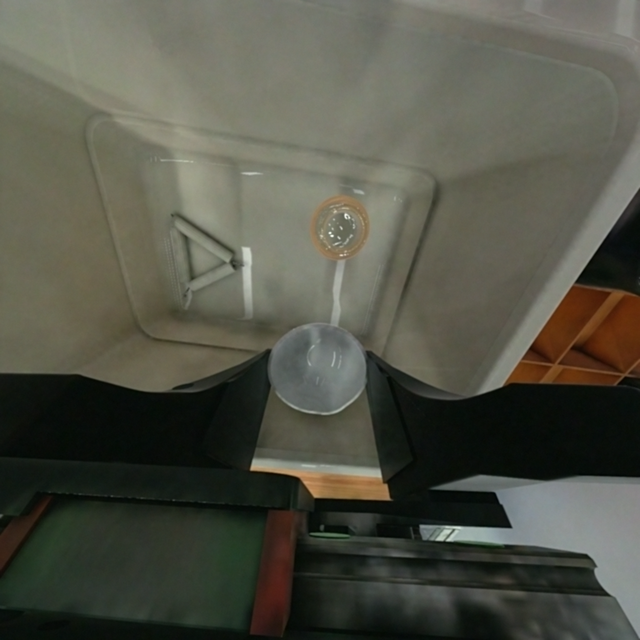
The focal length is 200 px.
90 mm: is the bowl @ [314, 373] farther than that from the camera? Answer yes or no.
Yes
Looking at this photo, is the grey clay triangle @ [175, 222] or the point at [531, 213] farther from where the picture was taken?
grey clay triangle @ [175, 222]
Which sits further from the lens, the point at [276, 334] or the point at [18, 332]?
point at [276, 334]
